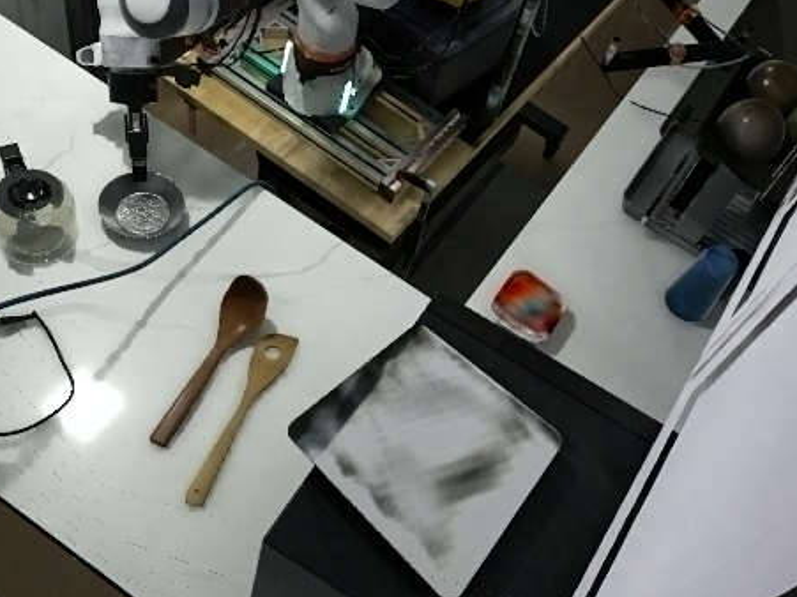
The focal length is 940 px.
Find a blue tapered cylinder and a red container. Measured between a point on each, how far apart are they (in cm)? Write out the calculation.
Blue tapered cylinder: at (686, 306), depth ~ 160.8 cm
Red container: at (513, 302), depth ~ 153.5 cm
Offset in the image plane ~ 30.2 cm
Depth offset = 160.8 - 153.5 = 7.3 cm
Total distance = sqrt(offset in the image plane**2 + depth offset**2) = sqrt(30.2**2 + 7.3**2) = 31.1 cm
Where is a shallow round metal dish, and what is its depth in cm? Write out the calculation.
Location: (158, 212)
Edges: (97, 204), (185, 204)
Size in pixels = 185 - 97 = 88 px
Physical size ~ 13.3 cm
Distance = focal length * physical size / size in pixels = 940 * 13.3 / 88 = 142.1 cm
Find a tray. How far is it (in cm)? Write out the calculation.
Location: (412, 449)
Edges: (356, 371), (508, 523)
Size in pixels = sqrt((508 - 356)**2 + (523 - 371)**2) = 215 px
Physical size ~ 22.8 cm
Distance = focal length * physical size / size in pixels = 940 * 22.8 / 215 = 99.7 cm
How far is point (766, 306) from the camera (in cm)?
91.9
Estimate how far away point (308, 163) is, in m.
1.893
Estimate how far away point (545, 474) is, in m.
1.040
